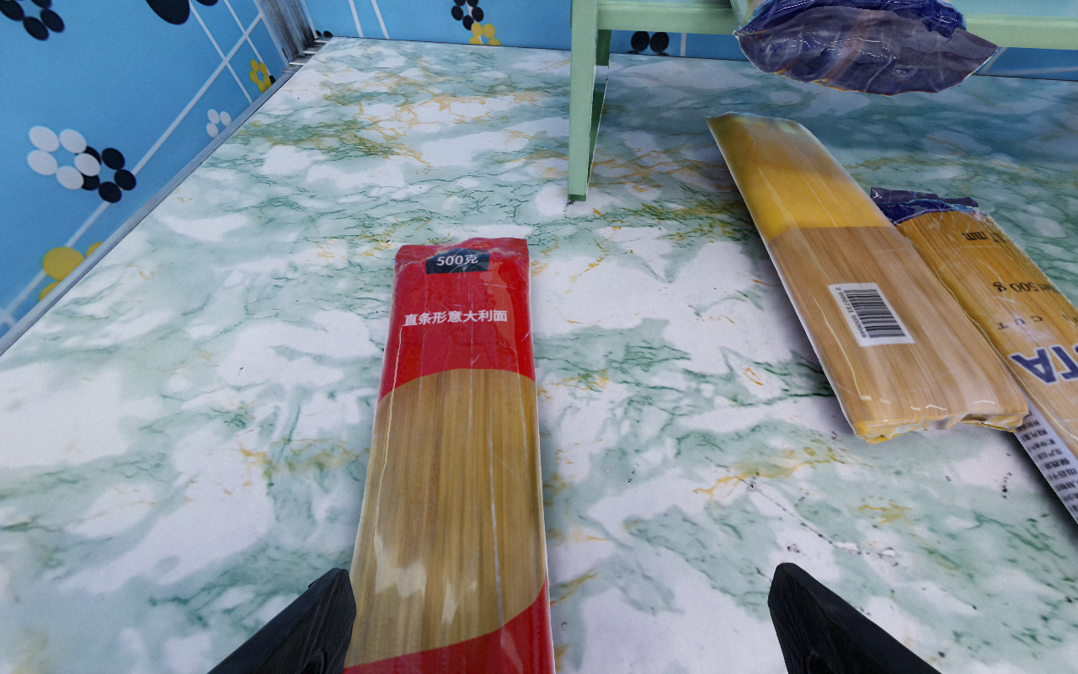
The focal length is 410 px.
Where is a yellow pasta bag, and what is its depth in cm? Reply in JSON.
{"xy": [840, 264], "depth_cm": 22.6}
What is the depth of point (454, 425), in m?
0.189
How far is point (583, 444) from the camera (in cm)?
21.1
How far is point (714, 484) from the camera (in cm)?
19.9
